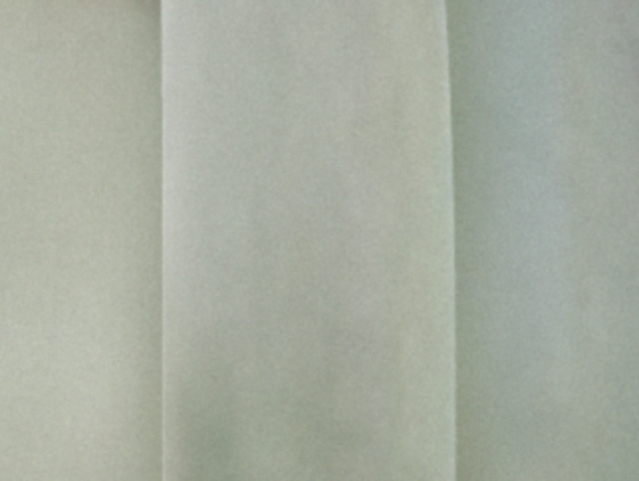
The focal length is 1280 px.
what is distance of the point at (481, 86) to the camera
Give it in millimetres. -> About 128 mm
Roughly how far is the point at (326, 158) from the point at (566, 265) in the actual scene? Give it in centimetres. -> About 4.3 cm
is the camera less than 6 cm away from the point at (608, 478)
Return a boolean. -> False
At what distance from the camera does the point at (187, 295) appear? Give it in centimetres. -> About 9.2 cm
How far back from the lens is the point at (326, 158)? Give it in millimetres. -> About 90 mm
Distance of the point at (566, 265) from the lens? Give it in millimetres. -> About 125 mm
